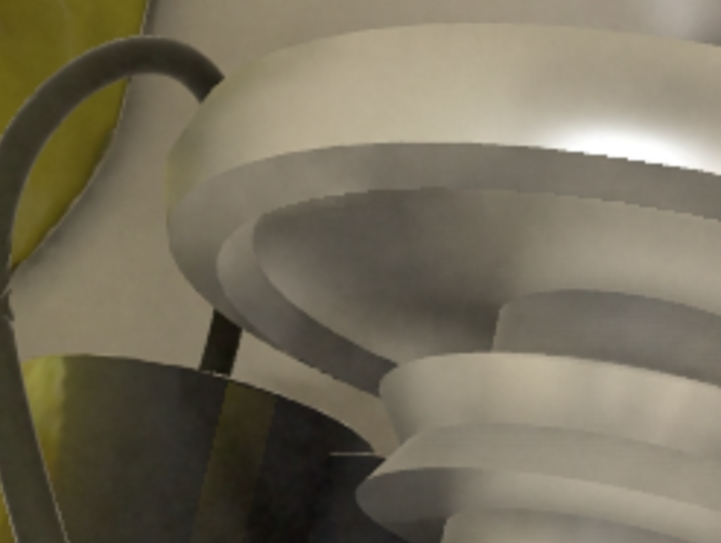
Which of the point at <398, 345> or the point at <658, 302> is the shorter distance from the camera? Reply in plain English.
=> The point at <658, 302>, by the look of it.
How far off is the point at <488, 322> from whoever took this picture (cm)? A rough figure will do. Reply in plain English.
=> Somewhere near 28 cm.
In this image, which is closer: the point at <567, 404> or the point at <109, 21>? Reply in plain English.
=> It looks like the point at <567, 404> is nearer.
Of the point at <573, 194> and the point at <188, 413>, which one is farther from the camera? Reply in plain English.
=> The point at <188, 413>.
